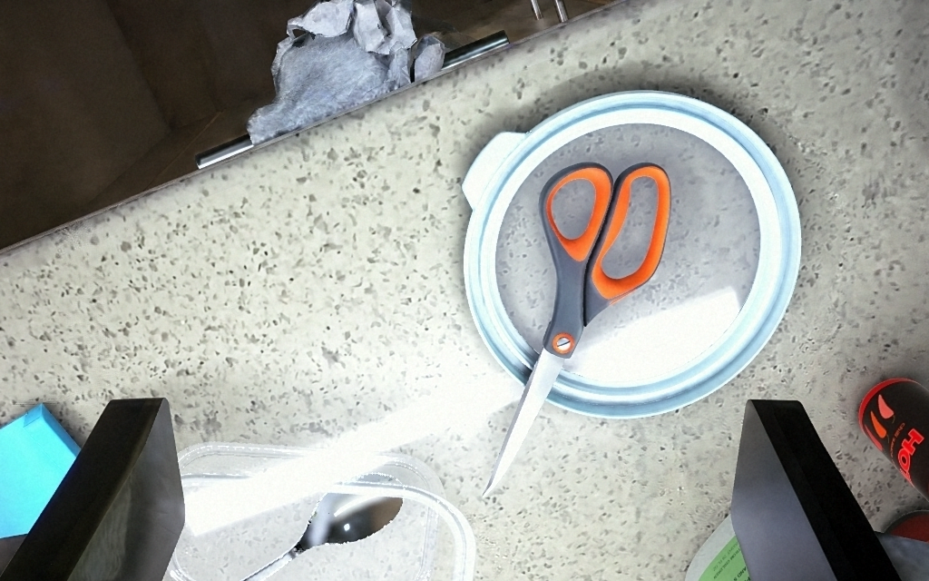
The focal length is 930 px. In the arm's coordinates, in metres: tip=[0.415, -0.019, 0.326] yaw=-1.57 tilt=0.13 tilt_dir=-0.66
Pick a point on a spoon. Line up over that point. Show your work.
Spoon: pixel (337, 509)
Going straight down, the gripper lands at: (404, 90)
Offset right in the picture ~ -0.045 m
Offset up in the picture ~ -0.246 m
Picture right, in the arm's axes = (cos(yaw), sin(yaw)) = (cos(-1.57), sin(-1.57)) = (0.001, -1.000)
Picture up, in the arm's axes = (-sin(yaw), cos(yaw)) = (1.000, 0.001)
Move = offset right * picture right + offset up * picture up = -0.045 * (0.001, -1.000) + (-0.246) * (1.000, 0.001) = (-0.246, 0.045) m
Goal = tip + move = (0.415, -0.019) + (-0.246, 0.045) = (0.169, 0.026) m
Distance to move = sqrt((-0.246)**2 + 0.045**2) = 0.250 m
Lined up before the move (within 0.02 m)? 0.250 >= 0.02, so no
